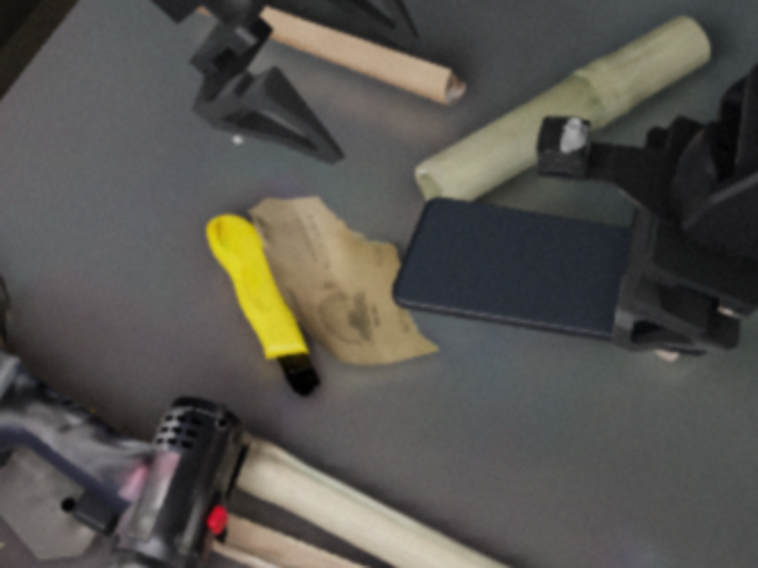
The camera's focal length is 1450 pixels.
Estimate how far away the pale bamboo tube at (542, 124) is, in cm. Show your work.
Real span ≈ 24.1 cm
Edge pixels: (422, 193), (703, 34)
Apparent span = √((703 - 422)² + (193 - 34)²) = 323 px
Depth = focal length · real span / apparent span = 1450 · 24.1 / 323 = 108.2 cm
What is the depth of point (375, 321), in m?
1.004
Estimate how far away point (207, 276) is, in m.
1.044
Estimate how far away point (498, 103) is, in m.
1.105
